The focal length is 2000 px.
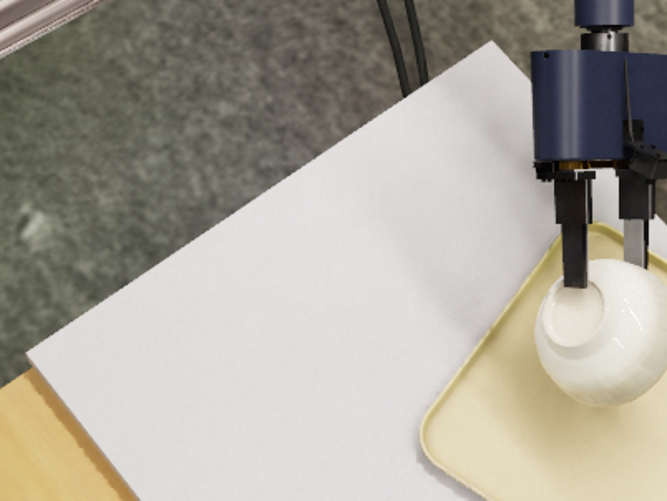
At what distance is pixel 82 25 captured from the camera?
2512 mm

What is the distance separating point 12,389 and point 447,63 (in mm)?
977

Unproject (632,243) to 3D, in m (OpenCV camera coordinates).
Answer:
(0.239, -0.006, 1.584)

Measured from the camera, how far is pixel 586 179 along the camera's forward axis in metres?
1.504

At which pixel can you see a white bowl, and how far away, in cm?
(623, 321), 151.2 cm

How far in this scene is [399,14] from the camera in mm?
2517

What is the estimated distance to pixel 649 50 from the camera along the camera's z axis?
249.1 cm

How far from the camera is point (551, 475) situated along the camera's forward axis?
5.265ft

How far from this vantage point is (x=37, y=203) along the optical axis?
2.403m

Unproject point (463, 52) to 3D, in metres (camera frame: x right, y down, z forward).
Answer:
(0.162, -0.247, 2.492)

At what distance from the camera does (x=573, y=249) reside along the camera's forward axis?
1.518 meters

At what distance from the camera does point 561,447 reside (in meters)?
1.615
